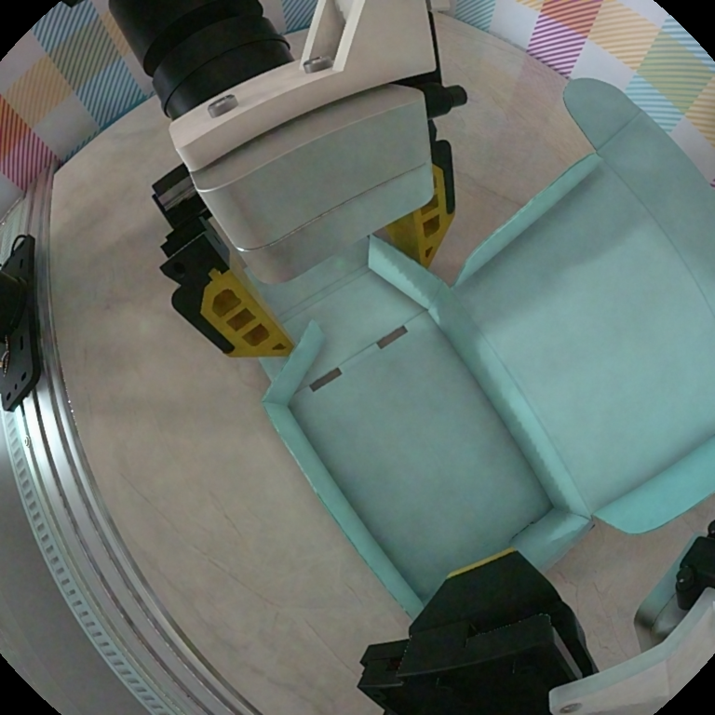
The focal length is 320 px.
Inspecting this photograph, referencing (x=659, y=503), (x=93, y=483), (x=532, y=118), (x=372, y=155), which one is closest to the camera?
(x=372, y=155)

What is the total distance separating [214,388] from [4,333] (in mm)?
253

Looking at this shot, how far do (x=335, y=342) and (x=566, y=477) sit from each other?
0.14m

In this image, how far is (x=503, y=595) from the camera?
0.08 m

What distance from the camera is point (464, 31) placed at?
299 millimetres

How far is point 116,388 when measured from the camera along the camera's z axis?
18.5 centimetres

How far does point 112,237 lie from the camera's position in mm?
217

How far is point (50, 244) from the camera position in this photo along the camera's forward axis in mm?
226

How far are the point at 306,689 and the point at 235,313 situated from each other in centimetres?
24.6

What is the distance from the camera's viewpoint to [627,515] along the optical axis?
0.09m

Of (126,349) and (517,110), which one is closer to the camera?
(126,349)

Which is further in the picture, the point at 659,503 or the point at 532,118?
the point at 532,118

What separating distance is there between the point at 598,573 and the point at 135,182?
0.52 meters

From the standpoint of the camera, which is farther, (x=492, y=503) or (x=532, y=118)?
(x=532, y=118)

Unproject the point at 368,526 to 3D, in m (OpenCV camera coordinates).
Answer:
(0.006, 0.093, 0.159)

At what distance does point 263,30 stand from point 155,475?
0.795ft

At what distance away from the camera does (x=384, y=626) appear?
146mm

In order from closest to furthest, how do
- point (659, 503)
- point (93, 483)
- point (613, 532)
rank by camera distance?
point (659, 503), point (613, 532), point (93, 483)

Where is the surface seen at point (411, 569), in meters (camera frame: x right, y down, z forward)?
(0.031, 0.120, 0.153)

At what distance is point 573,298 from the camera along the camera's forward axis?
11.5 cm

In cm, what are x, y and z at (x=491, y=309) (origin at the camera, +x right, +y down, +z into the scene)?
(6.1, -2.2, 13.6)

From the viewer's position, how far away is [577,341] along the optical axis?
11.6 centimetres

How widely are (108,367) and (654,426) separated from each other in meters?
0.34
